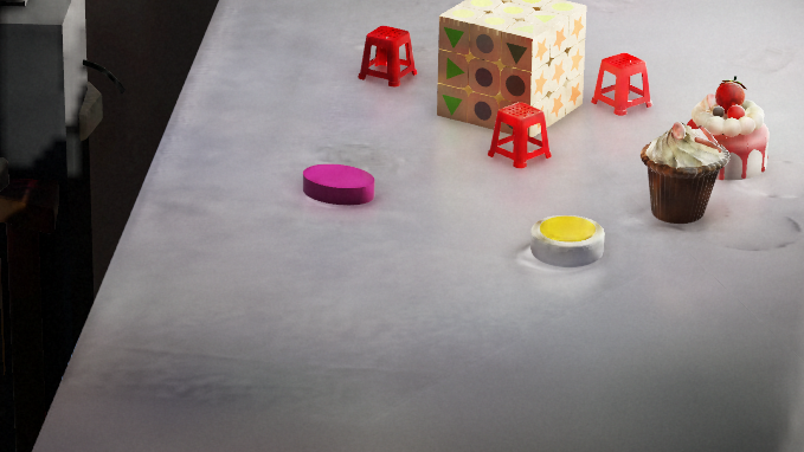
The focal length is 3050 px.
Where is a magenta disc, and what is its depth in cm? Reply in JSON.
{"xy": [353, 189], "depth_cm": 232.2}
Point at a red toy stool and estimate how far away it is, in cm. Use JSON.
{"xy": [383, 37], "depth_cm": 254.4}
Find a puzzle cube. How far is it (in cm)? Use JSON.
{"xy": [500, 36], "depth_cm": 243.3}
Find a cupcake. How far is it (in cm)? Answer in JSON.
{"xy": [690, 162], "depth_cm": 229.2}
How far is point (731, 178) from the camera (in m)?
2.397
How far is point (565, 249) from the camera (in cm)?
223.4
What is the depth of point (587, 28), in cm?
268.0
